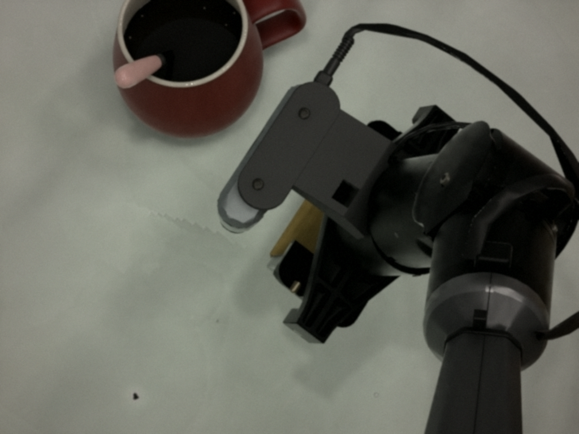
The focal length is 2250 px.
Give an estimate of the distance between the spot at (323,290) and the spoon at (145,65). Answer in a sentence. Measured in 3D, the distance from the spot at (323,290) to the spoon at (145,65) is 18.2cm.
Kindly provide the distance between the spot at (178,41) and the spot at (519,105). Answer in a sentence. The estimated distance from the spot at (519,105) to the spot at (178,41) is 27.2cm.
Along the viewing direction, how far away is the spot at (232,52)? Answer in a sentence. Relative to the camera, the spot at (232,52) sits at a depth of 134.6cm.
